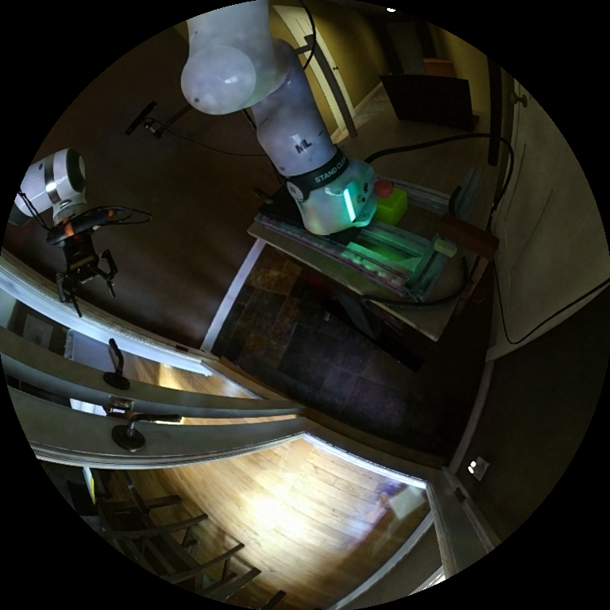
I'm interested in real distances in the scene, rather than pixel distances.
Operator: What's the spatial distance between the point at (493, 179) and the point at (392, 252)?
Robot: 16.2 in
Operator: What's the spatial distance between the point at (156, 261) and the point at (316, 238)?
Robot: 42.2 in
Operator: What's the spatial distance between the point at (364, 426) and the point at (387, 380)?
Robot: 10.1 in
Operator: Depth reading at the point at (283, 319)?
Robot: 53.1 in
Operator: Would the point at (493, 179) be farther from the viewpoint than the point at (387, 380)? Yes or no?
Robot: no
Operator: Quick one: the point at (156, 261) nearer the lens than the point at (316, 238)? Yes or no?
Robot: no
Operator: distance camera the point at (364, 426)
Robot: 35.3 in
